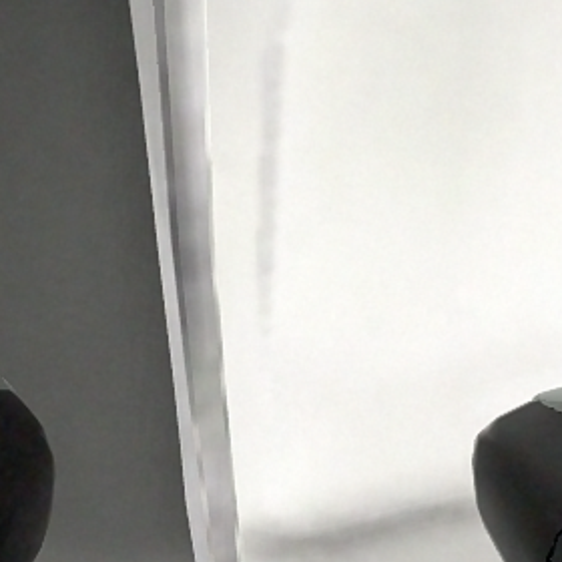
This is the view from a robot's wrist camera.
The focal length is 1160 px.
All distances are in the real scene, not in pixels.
1. Judging from the image, how far is the spot at pixel 79,191 from the spot at pixel 231,346?
about 4.9 cm
2. Distance of the spot at pixel 231,346 from camera < 10 cm?
no
3. Which is the more distant of the spot at pixel 115,358 and the spot at pixel 233,13?
the spot at pixel 115,358
4. depth of the spot at pixel 79,191
about 20.0 cm
5. Estimate the camera's range to the spot at pixel 77,211.
about 20.3 cm
6. Please tell me the depth of the spot at pixel 83,201 as seen from the camera.
about 20.2 cm
7. Work out how far the spot at pixel 119,217 is from the camera's viewpoint.
about 20.6 cm
8. Could you work out the distance between the spot at pixel 115,358 and the spot at pixel 83,201?
about 3.9 cm
